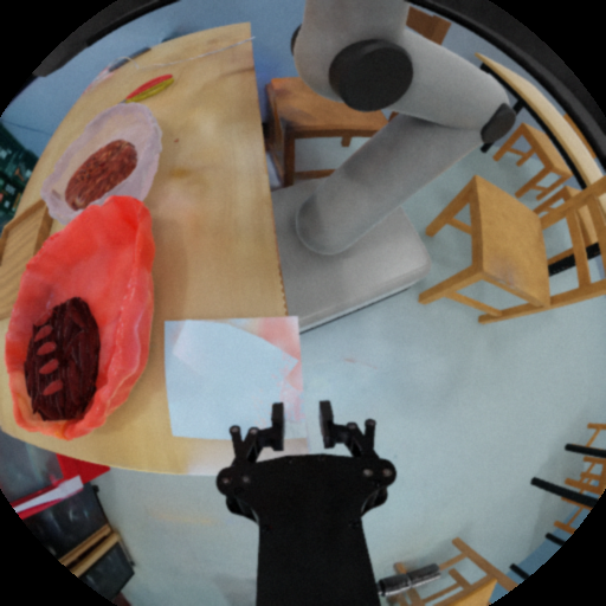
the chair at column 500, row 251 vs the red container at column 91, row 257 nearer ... The red container
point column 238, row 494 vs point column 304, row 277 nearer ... Point column 238, row 494
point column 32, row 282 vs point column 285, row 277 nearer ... Point column 32, row 282
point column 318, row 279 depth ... 71cm
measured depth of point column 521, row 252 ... 59cm
